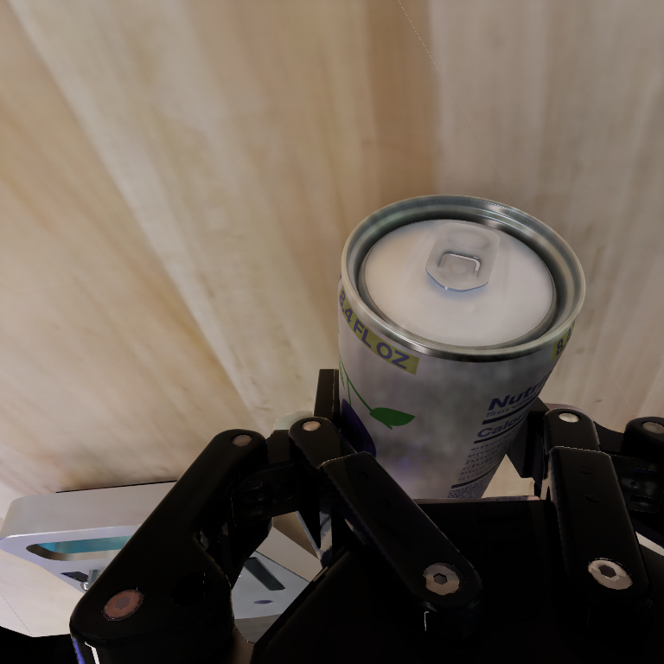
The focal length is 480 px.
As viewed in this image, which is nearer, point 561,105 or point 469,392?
point 469,392

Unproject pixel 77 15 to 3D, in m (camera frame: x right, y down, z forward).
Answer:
(-0.064, -0.079, 0.119)

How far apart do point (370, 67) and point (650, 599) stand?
0.131 metres

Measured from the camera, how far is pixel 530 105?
0.139 m

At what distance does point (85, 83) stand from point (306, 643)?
144 millimetres

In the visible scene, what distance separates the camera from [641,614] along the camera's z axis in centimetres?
6.6

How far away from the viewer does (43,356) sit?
0.209m

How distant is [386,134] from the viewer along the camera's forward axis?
14.4 centimetres

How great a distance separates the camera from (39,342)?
0.203m

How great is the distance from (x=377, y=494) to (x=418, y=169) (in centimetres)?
10.5

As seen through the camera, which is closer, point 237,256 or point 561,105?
point 561,105

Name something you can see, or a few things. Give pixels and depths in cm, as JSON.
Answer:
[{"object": "can", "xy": [450, 365], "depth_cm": 9.0}]

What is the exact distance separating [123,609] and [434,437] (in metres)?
0.068

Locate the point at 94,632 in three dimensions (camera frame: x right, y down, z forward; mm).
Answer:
(-34, 43, 69)

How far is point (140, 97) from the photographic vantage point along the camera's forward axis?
0.439 feet

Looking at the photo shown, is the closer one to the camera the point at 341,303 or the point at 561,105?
the point at 341,303

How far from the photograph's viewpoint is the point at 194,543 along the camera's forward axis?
0.085m

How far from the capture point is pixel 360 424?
0.124m
